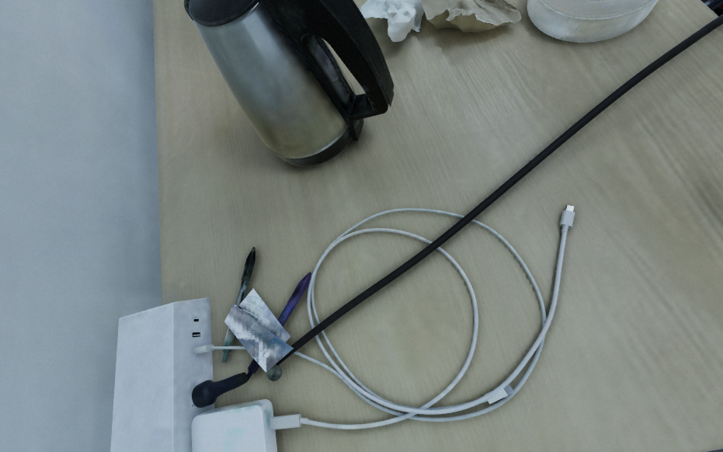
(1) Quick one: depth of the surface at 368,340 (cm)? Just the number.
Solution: 30.3
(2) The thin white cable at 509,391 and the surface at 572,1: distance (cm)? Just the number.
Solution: 42.5
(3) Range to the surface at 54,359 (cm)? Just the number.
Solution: 32.5
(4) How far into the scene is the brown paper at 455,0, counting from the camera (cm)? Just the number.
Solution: 40.0
